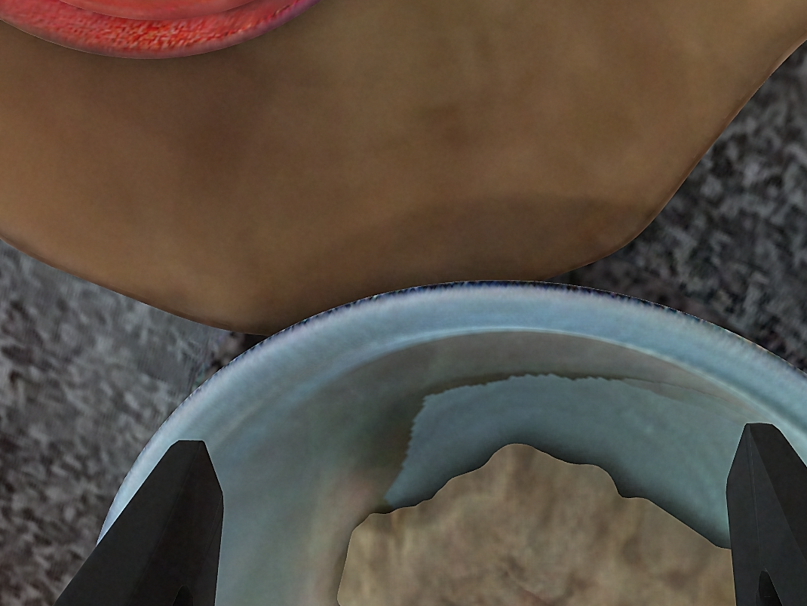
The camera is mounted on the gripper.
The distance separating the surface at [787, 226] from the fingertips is 0.27 metres.
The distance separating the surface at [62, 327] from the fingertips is 0.35 metres.
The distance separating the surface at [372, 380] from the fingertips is 0.24 metres.
